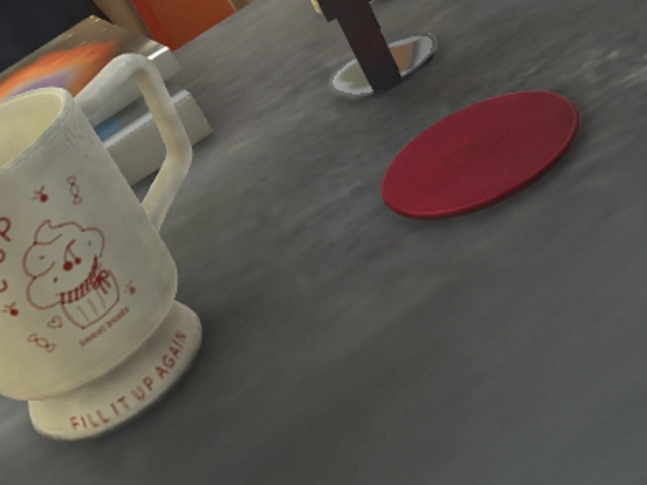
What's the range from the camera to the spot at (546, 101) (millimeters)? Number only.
493

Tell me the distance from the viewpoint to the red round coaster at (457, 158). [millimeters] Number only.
488

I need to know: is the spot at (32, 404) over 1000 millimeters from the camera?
no

